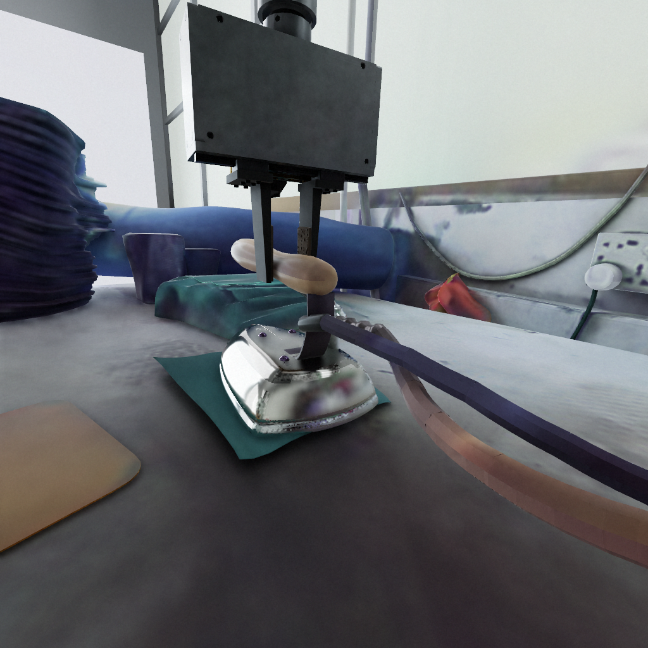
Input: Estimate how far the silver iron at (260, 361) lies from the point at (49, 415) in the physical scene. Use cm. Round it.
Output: 17 cm
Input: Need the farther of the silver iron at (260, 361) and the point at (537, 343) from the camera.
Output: The point at (537, 343)
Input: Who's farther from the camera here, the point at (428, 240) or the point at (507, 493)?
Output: The point at (428, 240)
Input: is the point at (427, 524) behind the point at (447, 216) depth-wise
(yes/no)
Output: No
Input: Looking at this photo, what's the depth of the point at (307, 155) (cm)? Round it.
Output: 26 cm
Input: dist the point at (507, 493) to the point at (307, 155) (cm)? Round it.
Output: 25 cm
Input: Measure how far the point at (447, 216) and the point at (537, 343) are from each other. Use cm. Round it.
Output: 40 cm
